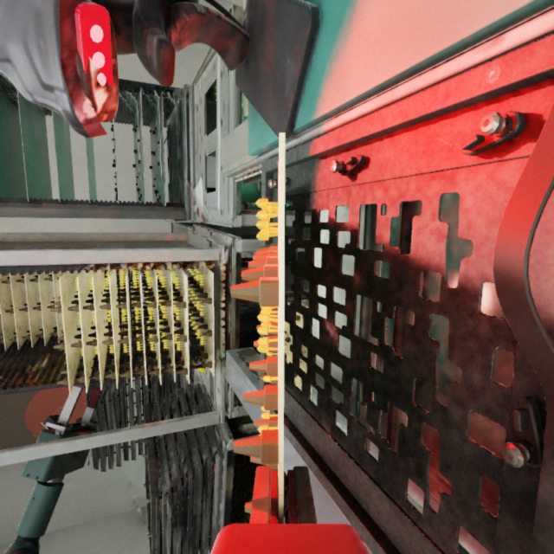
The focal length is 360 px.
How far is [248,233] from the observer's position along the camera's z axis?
37.13 inches

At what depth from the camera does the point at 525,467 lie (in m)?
0.125

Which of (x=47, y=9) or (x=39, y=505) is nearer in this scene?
(x=47, y=9)

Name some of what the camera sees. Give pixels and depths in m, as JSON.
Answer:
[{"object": "board rack", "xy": [168, 254], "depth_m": 0.554}]

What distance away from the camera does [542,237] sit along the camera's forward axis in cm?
11.7

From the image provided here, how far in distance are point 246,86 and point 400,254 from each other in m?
0.240

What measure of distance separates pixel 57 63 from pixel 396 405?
0.803 ft

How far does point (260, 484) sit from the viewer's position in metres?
0.123

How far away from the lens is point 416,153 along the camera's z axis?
166 mm

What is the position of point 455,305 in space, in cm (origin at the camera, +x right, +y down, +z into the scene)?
(7.5, 1.2, 15.1)

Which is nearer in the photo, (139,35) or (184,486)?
(139,35)

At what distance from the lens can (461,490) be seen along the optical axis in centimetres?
15.2

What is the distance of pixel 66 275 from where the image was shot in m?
0.519

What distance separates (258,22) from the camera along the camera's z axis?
11.63 inches

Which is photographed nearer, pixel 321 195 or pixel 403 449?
pixel 403 449

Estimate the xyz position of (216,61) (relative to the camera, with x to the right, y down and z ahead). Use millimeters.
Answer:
(-106, -380, 635)

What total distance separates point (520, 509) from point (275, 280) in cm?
12.0

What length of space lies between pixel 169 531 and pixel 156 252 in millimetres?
517
